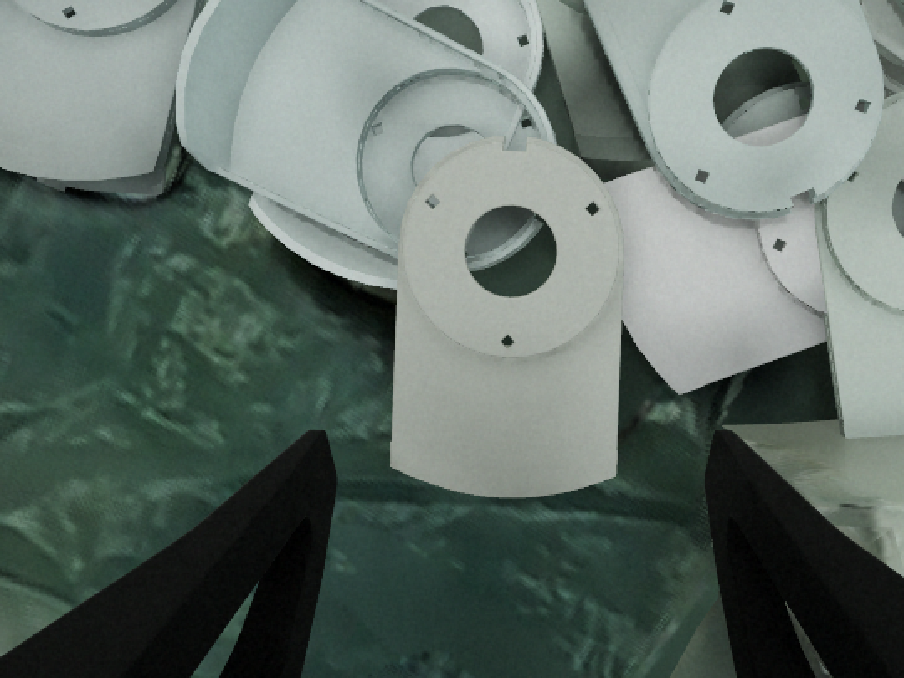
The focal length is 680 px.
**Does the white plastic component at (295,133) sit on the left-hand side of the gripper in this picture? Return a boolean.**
true

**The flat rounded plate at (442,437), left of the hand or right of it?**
For the flat rounded plate at (442,437), it's left.

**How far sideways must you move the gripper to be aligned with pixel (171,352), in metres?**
Just about 0.096 m to the left.

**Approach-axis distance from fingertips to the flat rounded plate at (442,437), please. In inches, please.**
1.4 in.

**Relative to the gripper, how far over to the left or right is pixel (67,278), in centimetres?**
Probably 12.3 cm to the left.

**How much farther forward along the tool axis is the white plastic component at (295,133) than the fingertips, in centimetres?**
The white plastic component at (295,133) is 8.1 cm ahead.

